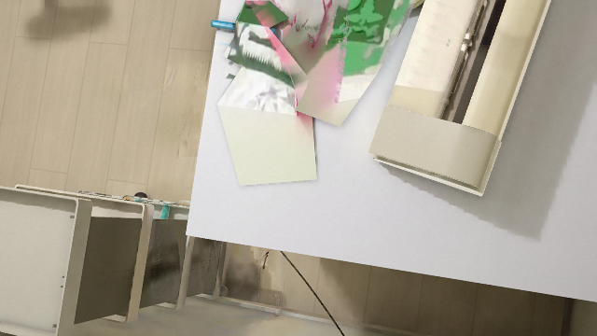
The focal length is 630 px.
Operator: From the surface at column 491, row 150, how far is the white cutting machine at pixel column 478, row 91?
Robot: 3.6 inches.
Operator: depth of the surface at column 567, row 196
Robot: 41.1 inches.
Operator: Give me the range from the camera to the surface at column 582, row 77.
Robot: 41.5 inches.
